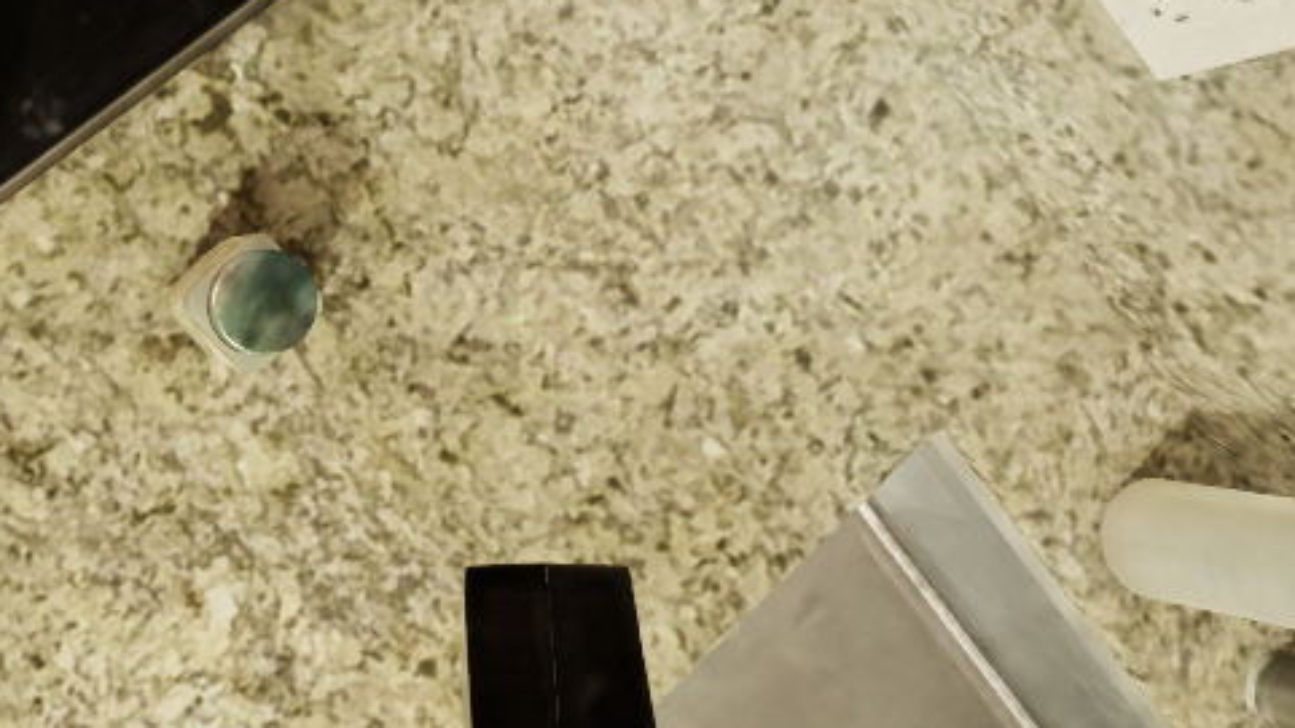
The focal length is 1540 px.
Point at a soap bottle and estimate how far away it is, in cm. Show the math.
Location: (1156, 549)
Edge pixels: (1270, 622), (1287, 497)
Span in the image = sqrt((1287 - 1270)**2 + (622 - 497)**2) = 126 px
Physical span ~ 6.0 cm
Distance from the camera = focal length * physical span / span in the image = 1540 * 6.0 / 126 = 73.3 cm
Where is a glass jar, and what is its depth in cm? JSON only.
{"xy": [197, 326], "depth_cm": 65.3}
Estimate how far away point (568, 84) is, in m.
0.801
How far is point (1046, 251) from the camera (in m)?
0.860
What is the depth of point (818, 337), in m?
0.819
